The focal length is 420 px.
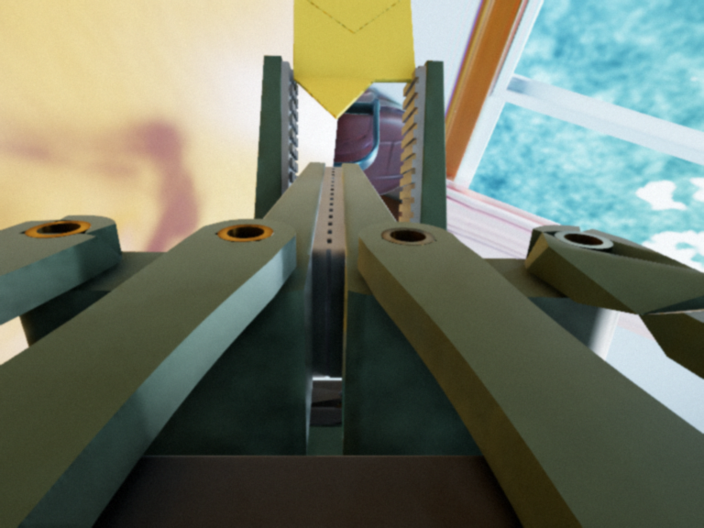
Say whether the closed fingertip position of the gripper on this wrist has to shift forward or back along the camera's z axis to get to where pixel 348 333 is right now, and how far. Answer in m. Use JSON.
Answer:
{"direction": "back", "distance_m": 0.076}

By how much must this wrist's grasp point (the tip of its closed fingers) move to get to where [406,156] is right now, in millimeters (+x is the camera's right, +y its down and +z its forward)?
(23, -17, 9)

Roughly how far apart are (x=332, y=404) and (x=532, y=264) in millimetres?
103

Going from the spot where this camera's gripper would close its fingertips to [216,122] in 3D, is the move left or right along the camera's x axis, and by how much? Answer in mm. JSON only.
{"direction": "left", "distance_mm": 86}

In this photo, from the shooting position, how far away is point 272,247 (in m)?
0.042

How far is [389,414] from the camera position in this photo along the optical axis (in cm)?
4.9

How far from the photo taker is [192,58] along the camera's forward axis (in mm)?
238

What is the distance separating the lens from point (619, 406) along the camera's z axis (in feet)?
0.072

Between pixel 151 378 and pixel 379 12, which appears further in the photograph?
pixel 379 12

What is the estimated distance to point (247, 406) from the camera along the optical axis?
0.049m

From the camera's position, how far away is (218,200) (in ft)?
1.061

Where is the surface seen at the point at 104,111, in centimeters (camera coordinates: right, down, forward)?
(-11.7, -7.2, 19.8)

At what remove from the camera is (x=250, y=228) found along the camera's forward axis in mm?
48

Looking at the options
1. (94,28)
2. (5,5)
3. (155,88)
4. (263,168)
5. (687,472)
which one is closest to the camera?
(687,472)

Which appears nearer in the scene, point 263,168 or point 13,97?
point 263,168

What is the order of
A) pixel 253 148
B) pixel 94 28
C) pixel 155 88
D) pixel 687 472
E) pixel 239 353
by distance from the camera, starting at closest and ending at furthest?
pixel 687 472 → pixel 239 353 → pixel 94 28 → pixel 155 88 → pixel 253 148

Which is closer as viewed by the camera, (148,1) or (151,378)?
(151,378)

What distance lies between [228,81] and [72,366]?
29.1cm

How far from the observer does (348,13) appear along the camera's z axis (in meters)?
0.127

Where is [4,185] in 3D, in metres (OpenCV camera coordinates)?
(-0.139, -0.031, 0.168)

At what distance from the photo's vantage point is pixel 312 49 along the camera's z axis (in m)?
0.124

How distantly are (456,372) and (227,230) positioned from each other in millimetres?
30

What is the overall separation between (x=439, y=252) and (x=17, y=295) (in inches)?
1.50

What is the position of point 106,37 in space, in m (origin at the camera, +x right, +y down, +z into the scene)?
(-0.108, -0.100, 0.184)

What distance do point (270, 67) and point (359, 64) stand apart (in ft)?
0.086

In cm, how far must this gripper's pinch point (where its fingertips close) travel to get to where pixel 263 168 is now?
2.2
